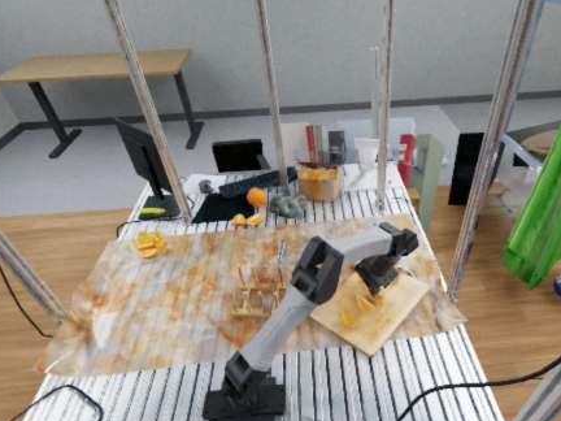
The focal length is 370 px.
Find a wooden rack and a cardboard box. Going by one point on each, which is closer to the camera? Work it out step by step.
Wooden rack: pixel (249, 312), depth ~ 116.2 cm
Cardboard box: pixel (322, 183), depth ~ 157.2 cm
Comparison: 116.2 < 157.2
Closer: wooden rack
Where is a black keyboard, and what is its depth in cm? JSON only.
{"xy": [262, 183], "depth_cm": 170.3}
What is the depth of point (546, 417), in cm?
60.1
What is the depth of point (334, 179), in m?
1.566
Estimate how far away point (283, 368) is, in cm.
105.1
